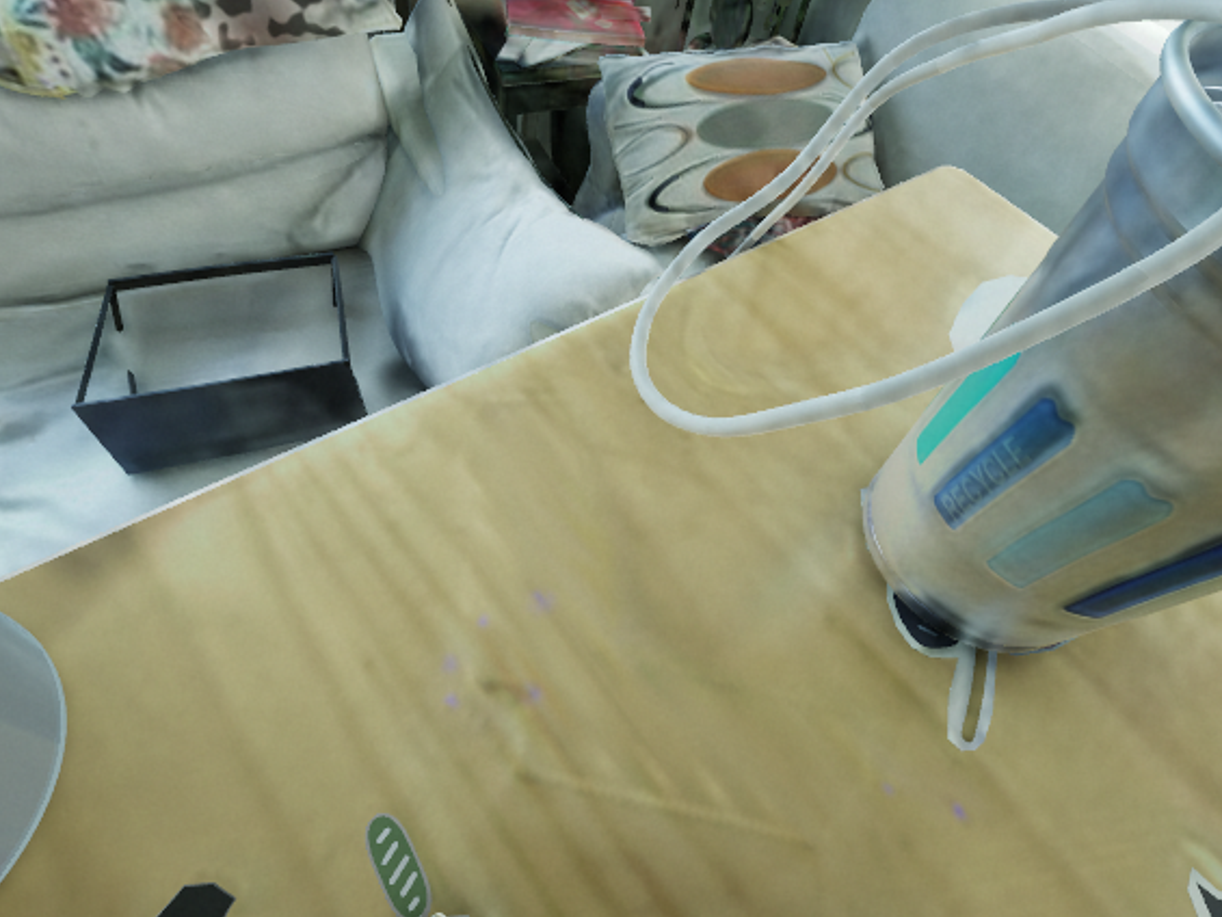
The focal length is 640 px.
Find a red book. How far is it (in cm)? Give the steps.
Pixel: (578, 22)
Edge pixels: (506, 9), (642, 26)
Apparent span = √((642 − 506)² + (26 − 9)²) = 137 px
True span ≈ 24.5 cm
Depth = focal length × true span ÷ apparent span = 640 × 24.5 ÷ 137 = 114.5 cm
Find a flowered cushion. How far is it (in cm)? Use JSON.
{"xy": [33, 11], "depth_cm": 79.2}
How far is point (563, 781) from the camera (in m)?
0.15
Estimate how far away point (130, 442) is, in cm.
76.7
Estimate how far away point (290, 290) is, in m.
1.01
